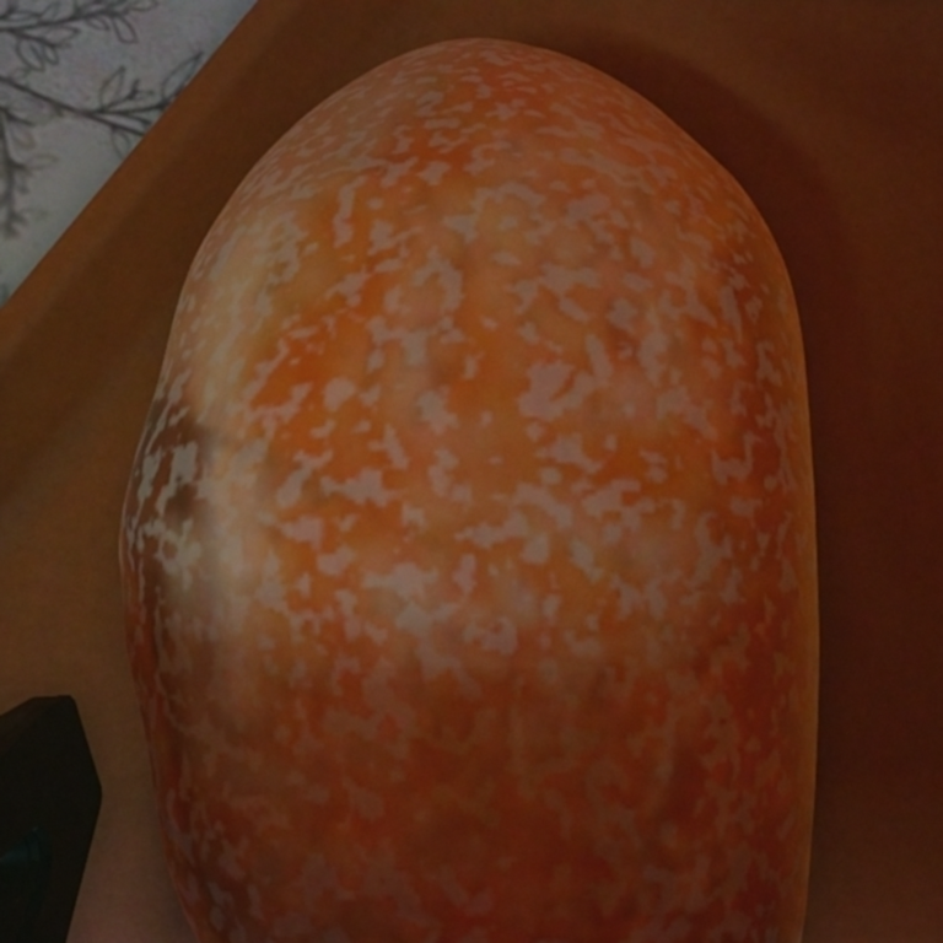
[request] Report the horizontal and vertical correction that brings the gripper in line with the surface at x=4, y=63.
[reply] Left 7.7 cm, then up 5.6 cm.
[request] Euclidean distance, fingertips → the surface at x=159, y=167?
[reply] Approximately 8.3 cm.
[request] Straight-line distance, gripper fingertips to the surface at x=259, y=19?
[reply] Approximately 9.7 cm.
